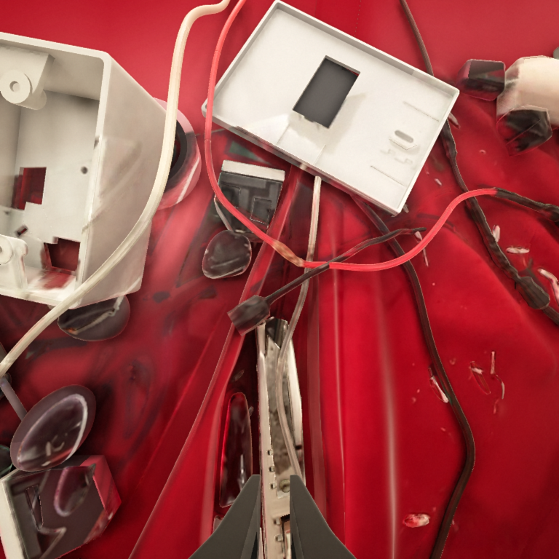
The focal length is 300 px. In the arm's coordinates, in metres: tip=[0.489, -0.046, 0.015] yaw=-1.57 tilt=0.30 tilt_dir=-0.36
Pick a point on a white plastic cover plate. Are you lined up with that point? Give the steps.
White plastic cover plate: at (372, 134)
Going straight down, the gripper lands at: (265, 435)
Error right in the image ≈ 0.061 m
Error up in the image ≈ 0.165 m
Image right, in the arm's axes = (cos(yaw), sin(yaw)) = (cos(-1.57), sin(-1.57)) = (0.001, -1.000)
Image up, in the arm's axes = (-sin(yaw), cos(yaw)) = (1.000, 0.001)
Move = error right × image right + error up × image up = 0.061 × (0.001, -1.000) + 0.165 × (1.000, 0.001) = (0.165, -0.061) m
Target = tip + move = (0.489, -0.046) + (0.165, -0.061) = (0.654, -0.107) m
Distance to move = √(0.165² + (-0.061)²) = 0.176 m
Lined up (within 0.02 m)? 0.176 ≥ 0.02, so no
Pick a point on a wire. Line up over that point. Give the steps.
Wire: at (470, 464)
Going straight down, the gripper lands at: (265, 435)
Error right in the image ≈ 0.120 m
Error up in the image ≈ -0.024 m
Image right, in the arm's axes = (cos(yaw), sin(yaw)) = (cos(-1.57), sin(-1.57)) = (0.001, -1.000)
Image up, in the arm's axes = (-sin(yaw), cos(yaw)) = (1.000, 0.001)
Move = error right × image right + error up × image up = 0.120 × (0.001, -1.000) + (-0.024) × (1.000, 0.001) = (-0.024, -0.120) m
Target = tip + move = (0.489, -0.046) + (-0.024, -0.120) = (0.465, -0.166) m
Distance to move = √((-0.024)² + (-0.120)²) = 0.122 m
Lined up before moving (within 0.02 m)? 0.122 ≥ 0.02, so no
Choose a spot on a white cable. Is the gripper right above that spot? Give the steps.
White cable: at (94, 277)
Going straight down, the gripper lands at: (265, 435)
Error right in the image ≈ -0.066 m
Error up in the image ≈ 0.073 m
Image right, in the arm's axes = (cos(yaw), sin(yaw)) = (cos(-1.57), sin(-1.57)) = (0.001, -1.000)
Image up, in the arm's axes = (-sin(yaw), cos(yaw)) = (1.000, 0.001)
Move = error right × image right + error up × image up = -0.066 × (0.001, -1.000) + 0.073 × (1.000, 0.001) = (0.073, 0.066) m
Target = tip + move = (0.489, -0.046) + (0.073, 0.066) = (0.562, 0.020) m
Distance to move = √(0.073² + 0.066²) = 0.098 m
Lined up (within 0.02 m)? 0.098 ≥ 0.02, so no
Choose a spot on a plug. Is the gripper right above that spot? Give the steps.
Plug: at (487, 88)
Going straight down, the gripper lands at: (265, 435)
Error right in the image ≈ 0.150 m
Error up in the image ≈ 0.214 m
Image right, in the arm's axes = (cos(yaw), sin(yaw)) = (cos(-1.57), sin(-1.57)) = (0.001, -1.000)
Image up, in the arm's axes = (-sin(yaw), cos(yaw)) = (1.000, 0.001)
Move = error right × image right + error up × image up = 0.150 × (0.001, -1.000) + 0.214 × (1.000, 0.001) = (0.214, -0.150) m
Target = tip + move = (0.489, -0.046) + (0.214, -0.150) = (0.703, -0.196) m
Distance to move = √(0.214² + (-0.150)²) = 0.261 m
Lined up (within 0.02 m)? 0.261 ≥ 0.02, so no
